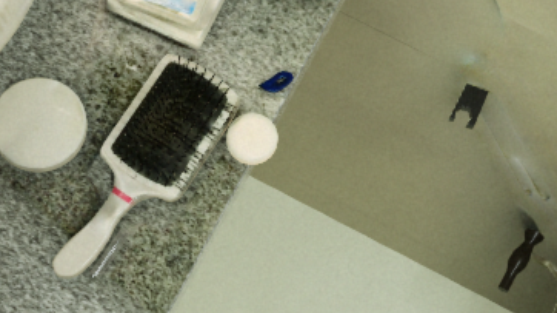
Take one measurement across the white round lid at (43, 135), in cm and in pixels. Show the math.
Real span ≈ 8.6 cm
Edge pixels: (18, 83), (59, 166)
Span in pixels = √((59 - 18)² + (166 - 83)²) = 93 px
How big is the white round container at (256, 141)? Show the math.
Real span ≈ 4.7 cm
Edge pixels: (234, 156), (270, 120)
Span in pixels = √((270 - 234)² + (156 - 120)²) = 51 px
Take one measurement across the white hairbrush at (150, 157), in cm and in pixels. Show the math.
Real span ≈ 22.7 cm
Edge pixels: (70, 279), (208, 71)
Span in pixels = √((208 - 70)² + (279 - 71)²) = 250 px
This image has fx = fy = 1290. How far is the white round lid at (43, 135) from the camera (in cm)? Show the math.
Depth = focal length · real span / span in pixels = 1290 · 8.6 / 93 = 119.3 cm
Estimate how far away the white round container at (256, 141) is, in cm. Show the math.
Depth = focal length · real span / span in pixels = 1290 · 4.7 / 51 = 118.9 cm
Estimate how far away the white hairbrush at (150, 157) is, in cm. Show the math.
Depth = focal length · real span / span in pixels = 1290 · 22.7 / 250 = 117.1 cm
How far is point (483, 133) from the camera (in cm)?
149.1
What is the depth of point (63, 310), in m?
1.13
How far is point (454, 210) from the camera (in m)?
1.76
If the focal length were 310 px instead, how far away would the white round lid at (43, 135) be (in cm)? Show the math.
Depth = focal length · real span / span in pixels = 310 · 8.6 / 93 = 28.7 cm
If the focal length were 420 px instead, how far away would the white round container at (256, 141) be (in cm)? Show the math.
Depth = focal length · real span / span in pixels = 420 · 4.7 / 51 = 38.7 cm
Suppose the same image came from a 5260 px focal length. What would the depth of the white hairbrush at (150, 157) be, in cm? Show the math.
Depth = focal length · real span / span in pixels = 5260 · 22.7 / 250 = 477.6 cm
